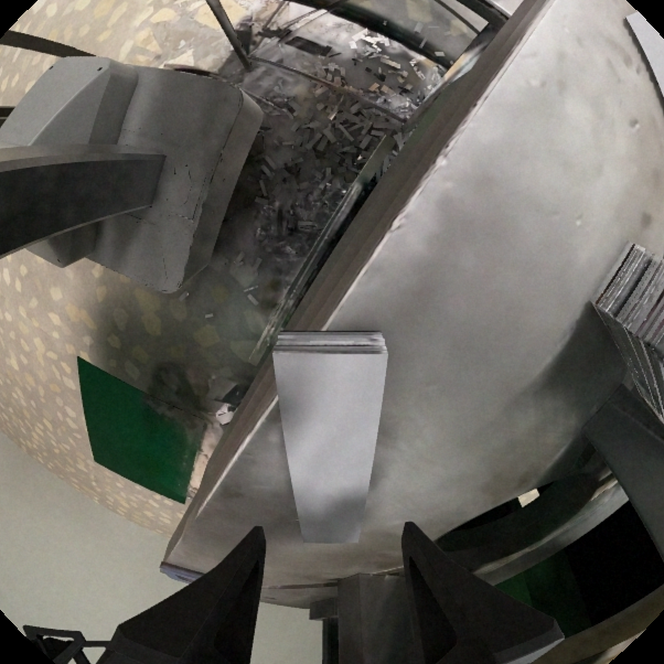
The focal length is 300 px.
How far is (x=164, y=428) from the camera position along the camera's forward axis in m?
1.234

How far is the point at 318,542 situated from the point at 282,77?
93.0cm

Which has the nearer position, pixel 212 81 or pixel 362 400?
pixel 362 400

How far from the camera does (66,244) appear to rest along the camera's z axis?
0.463 metres

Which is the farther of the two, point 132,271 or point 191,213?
point 132,271

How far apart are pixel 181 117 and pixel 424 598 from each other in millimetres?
740

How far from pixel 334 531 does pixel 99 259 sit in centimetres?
79.9

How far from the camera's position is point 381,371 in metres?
0.096

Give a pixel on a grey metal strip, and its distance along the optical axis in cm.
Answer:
(332, 338), 10.4 cm

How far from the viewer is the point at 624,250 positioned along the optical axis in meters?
0.086

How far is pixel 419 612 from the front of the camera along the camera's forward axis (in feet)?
0.236

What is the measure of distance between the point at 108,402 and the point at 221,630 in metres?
1.546

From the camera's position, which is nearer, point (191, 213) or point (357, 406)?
point (357, 406)

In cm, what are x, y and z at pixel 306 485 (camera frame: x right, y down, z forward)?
(-1.2, 7.2, 12.9)

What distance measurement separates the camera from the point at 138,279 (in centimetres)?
62.6

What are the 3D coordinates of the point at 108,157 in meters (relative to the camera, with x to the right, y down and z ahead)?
(-0.356, -0.275, 0.329)

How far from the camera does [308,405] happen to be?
10.3 cm

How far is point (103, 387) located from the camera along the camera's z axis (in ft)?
3.698
